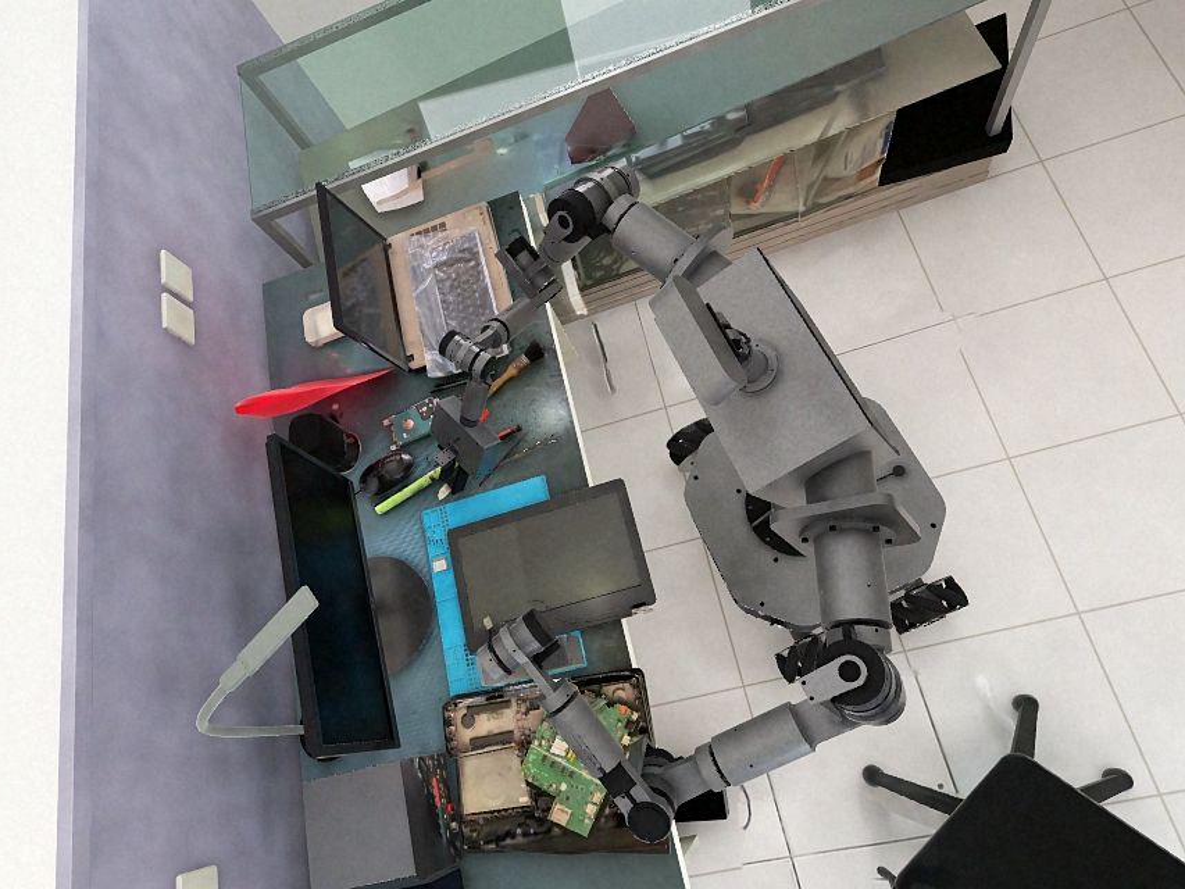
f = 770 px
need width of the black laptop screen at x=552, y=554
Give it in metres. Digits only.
0.18
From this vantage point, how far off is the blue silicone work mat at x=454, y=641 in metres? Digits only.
1.46
